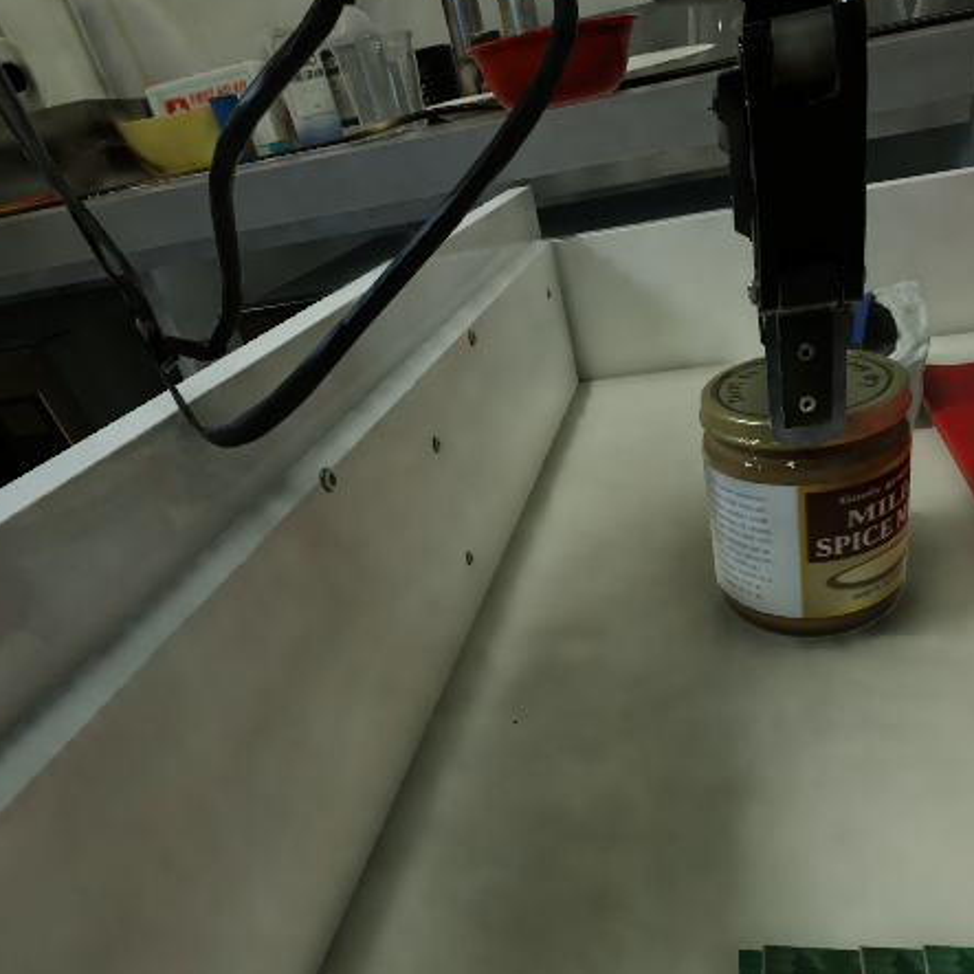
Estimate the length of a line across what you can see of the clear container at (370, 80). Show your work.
Physical span ≈ 10.3 cm
Edge pixels: (345, 87), (417, 64)
Span in pixels = √((417 - 345)² + (87 - 64)²) = 76 px
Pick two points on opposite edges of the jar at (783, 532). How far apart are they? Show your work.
Physical span ≈ 6.9 cm
Edge pixels: (712, 539), (907, 522)
Span in pixels = √((907 - 712)² + (539 - 522)²) = 196 px
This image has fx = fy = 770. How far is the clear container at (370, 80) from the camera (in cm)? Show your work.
Depth = focal length × physical span / span in pixels = 770 × 10.3 / 76 = 104.4 cm
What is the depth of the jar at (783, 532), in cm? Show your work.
Depth = focal length × physical span / span in pixels = 770 × 6.9 / 196 = 27.1 cm
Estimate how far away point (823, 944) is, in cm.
19.2
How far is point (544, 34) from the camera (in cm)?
64.0
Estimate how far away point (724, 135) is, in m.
0.211
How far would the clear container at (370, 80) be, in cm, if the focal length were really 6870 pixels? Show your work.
Depth = focal length × physical span / span in pixels = 6870 × 10.3 / 76 = 931.1 cm
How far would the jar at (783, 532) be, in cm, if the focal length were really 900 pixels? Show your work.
Depth = focal length × physical span / span in pixels = 900 × 6.9 / 196 = 31.7 cm
